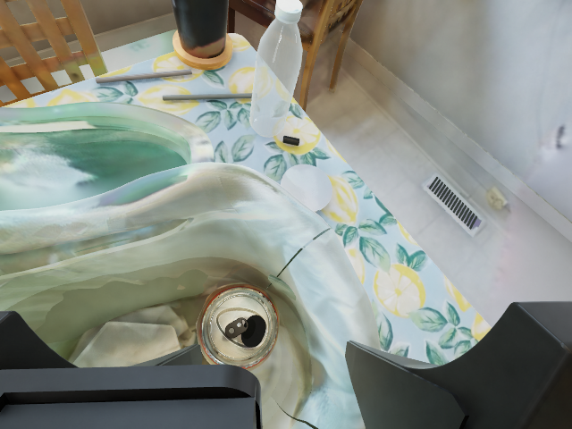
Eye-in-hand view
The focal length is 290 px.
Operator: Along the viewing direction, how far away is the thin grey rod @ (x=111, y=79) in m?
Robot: 0.448m
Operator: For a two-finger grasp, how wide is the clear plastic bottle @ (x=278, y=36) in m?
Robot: 0.054m
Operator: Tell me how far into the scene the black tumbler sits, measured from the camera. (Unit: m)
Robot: 0.477m
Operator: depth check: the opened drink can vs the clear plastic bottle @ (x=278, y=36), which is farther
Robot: the clear plastic bottle
